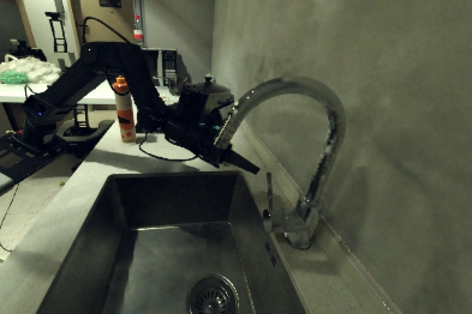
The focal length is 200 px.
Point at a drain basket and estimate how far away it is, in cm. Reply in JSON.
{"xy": [209, 307], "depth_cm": 50.3}
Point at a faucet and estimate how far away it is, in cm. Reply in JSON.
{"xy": [272, 219], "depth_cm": 36.2}
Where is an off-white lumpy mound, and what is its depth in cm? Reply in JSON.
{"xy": [47, 71], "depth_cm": 150.7}
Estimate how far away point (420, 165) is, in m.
0.244
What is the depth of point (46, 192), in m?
1.634
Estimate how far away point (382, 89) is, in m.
0.290
